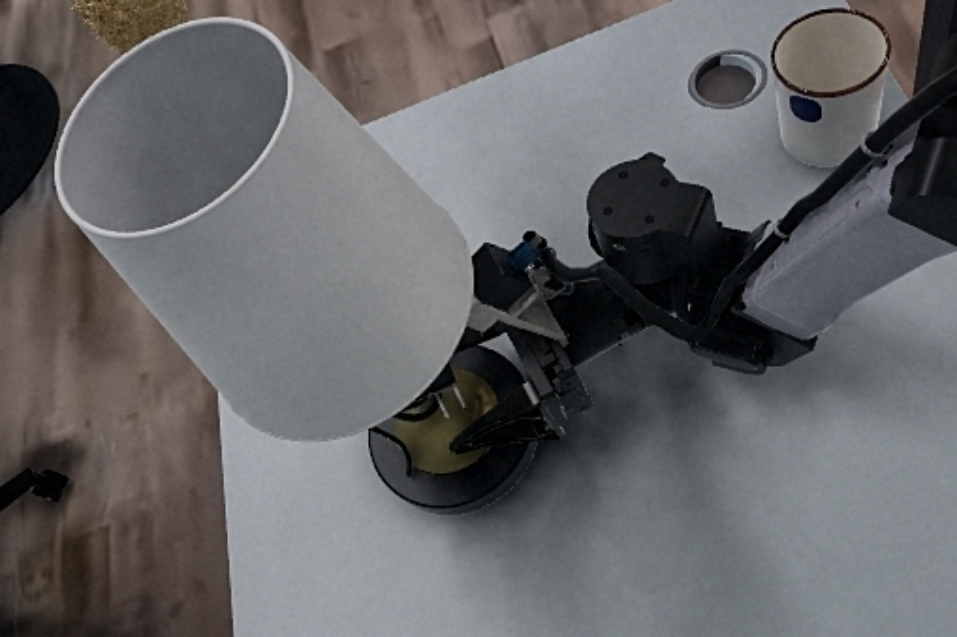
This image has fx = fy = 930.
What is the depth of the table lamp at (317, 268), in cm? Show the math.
Real size: about 14.2 cm
Edges: (206, 377), (412, 178)
Apparent size = sqrt((412 - 206)^2 + (377 - 178)^2) = 286 px
Distance = focal length * real size / apparent size = 930 * 14.2 / 286 = 46.2 cm
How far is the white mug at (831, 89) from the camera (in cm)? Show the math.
Real size: about 11.6 cm
Edges: (831, 7), (831, 167)
Apparent size = 167 - 7 = 160 px
Distance = focal length * real size / apparent size = 930 * 11.6 / 160 = 67.4 cm
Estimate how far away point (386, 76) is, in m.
2.029
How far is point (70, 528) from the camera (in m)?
1.740
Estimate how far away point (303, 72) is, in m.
0.398
